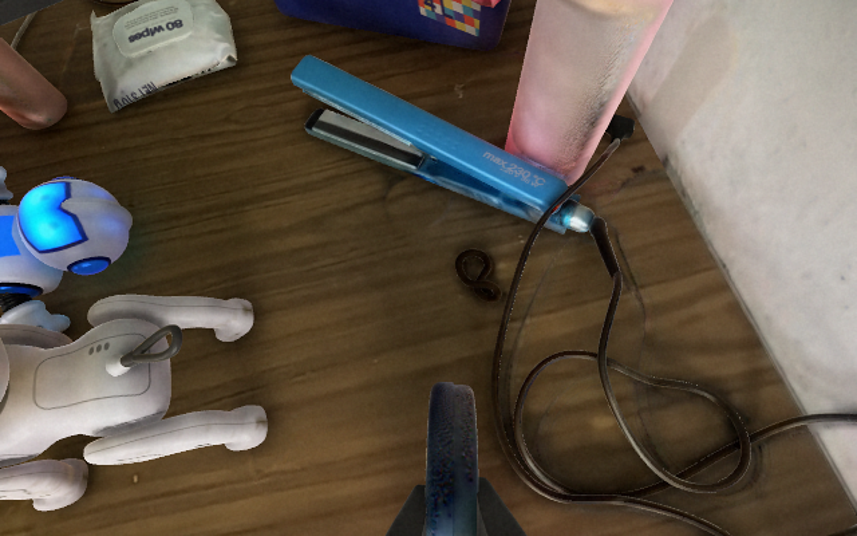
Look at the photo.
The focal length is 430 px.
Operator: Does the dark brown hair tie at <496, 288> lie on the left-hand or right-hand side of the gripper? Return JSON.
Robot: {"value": "right"}
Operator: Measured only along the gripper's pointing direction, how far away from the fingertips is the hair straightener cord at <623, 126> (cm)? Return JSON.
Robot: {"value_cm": 32.4}
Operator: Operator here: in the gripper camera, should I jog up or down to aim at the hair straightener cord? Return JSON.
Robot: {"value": "up"}
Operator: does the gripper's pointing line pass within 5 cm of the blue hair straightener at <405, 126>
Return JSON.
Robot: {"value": false}
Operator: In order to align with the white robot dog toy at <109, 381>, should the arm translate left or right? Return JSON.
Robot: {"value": "left"}
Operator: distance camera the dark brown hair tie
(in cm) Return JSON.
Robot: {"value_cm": 33.8}
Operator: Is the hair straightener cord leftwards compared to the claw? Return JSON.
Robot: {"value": false}
